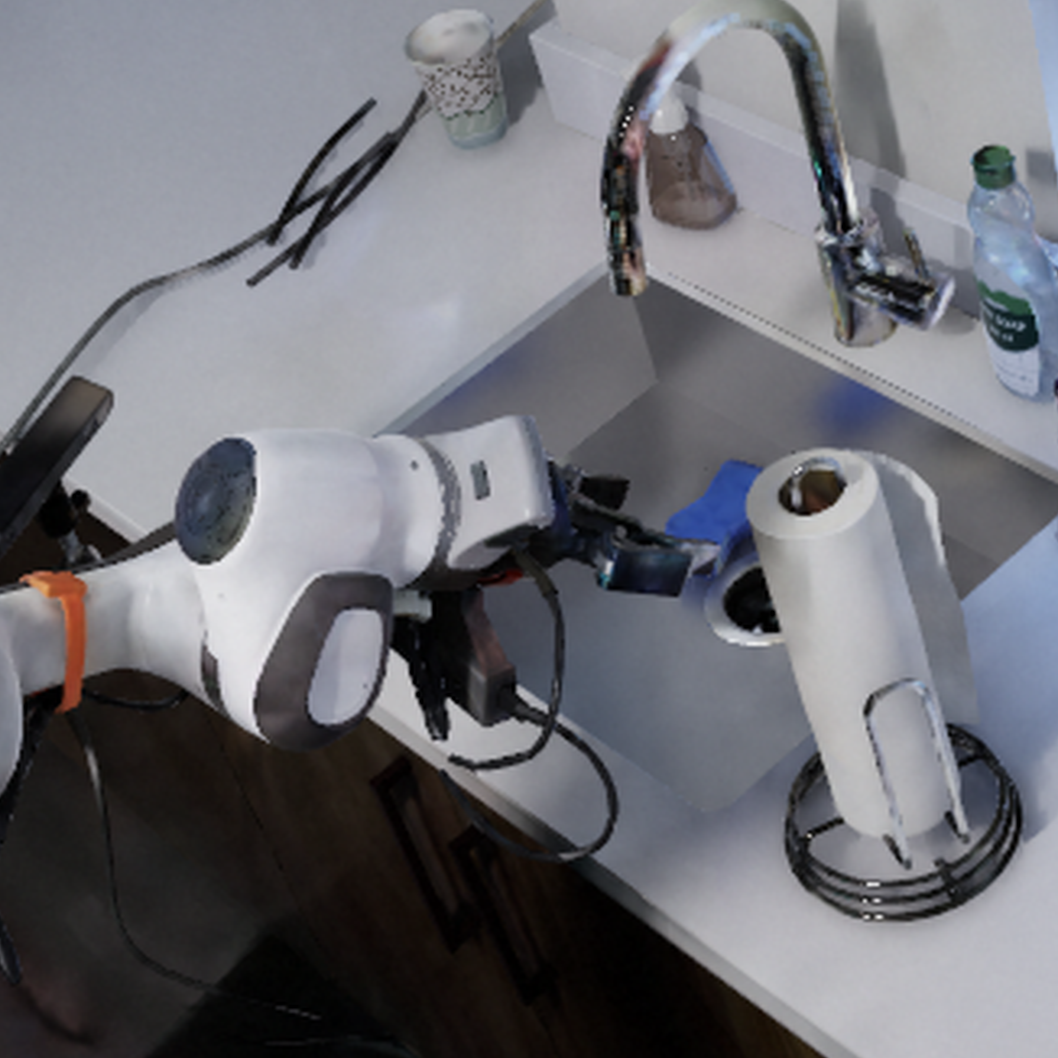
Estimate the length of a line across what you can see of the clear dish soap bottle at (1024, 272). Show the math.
Real span ~ 6.1 cm
Edge pixels: (977, 281), (1054, 268)
Apparent span = sqrt((1054 - 977)**2 + (281 - 268)**2) = 78 px
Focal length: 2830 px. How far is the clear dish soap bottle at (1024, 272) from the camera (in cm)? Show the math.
Distance = focal length * real span / apparent span = 2830 * 6.1 / 78 = 221.3 cm
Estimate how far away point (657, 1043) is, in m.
2.229
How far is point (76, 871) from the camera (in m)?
3.366
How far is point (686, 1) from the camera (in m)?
2.440
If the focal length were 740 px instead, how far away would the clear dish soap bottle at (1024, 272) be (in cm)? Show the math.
Distance = focal length * real span / apparent span = 740 * 6.1 / 78 = 57.9 cm
